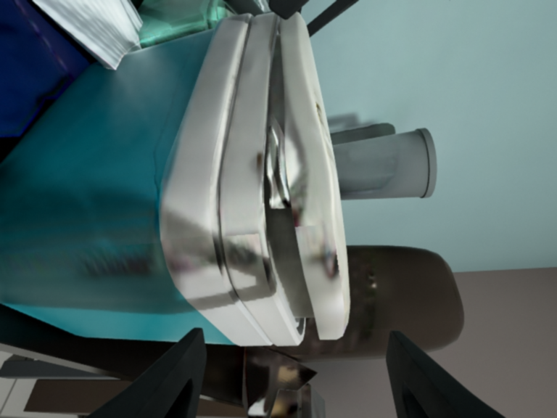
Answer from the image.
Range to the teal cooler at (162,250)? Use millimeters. 136
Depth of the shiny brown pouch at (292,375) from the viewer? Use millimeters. 636
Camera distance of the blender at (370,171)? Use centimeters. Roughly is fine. 62
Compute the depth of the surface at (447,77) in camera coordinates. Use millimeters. 626
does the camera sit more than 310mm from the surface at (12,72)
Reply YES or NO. NO.
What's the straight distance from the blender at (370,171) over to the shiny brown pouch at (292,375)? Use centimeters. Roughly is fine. 45
